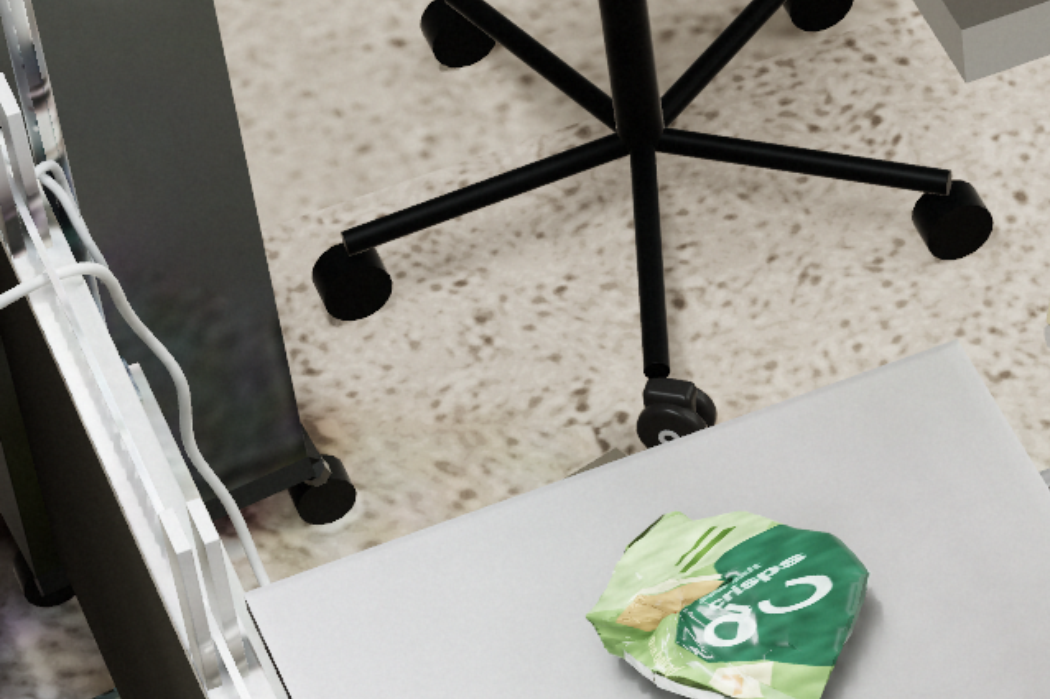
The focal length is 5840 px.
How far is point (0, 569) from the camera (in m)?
5.633
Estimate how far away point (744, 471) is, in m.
4.576
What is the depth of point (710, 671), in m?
4.374
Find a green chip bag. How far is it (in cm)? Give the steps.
Position in the image: (723, 589)
Opposite edges: (612, 572), (847, 641)
Apparent span = √((847 − 612)² + (641 − 572)²) = 245 px
Real span ≈ 18.6 cm
Depth = focal length × real span ÷ apparent span = 5840 × 18.6 ÷ 245 = 443.4 cm
